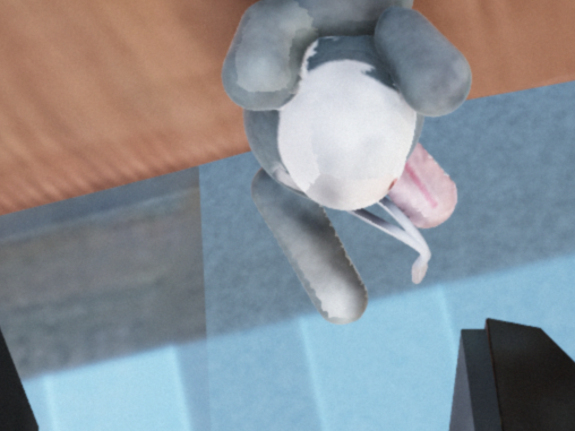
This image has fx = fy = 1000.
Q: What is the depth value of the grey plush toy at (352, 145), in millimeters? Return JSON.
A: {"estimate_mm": 157}
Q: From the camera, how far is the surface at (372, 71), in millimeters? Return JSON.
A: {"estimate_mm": 164}
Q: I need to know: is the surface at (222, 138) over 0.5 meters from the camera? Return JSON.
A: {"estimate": false}
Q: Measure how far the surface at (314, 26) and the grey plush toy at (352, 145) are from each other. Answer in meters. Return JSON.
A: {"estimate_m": 0.025}
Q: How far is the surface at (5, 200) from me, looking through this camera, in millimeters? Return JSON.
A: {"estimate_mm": 242}
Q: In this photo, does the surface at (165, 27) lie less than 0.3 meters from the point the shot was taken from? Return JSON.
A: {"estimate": true}
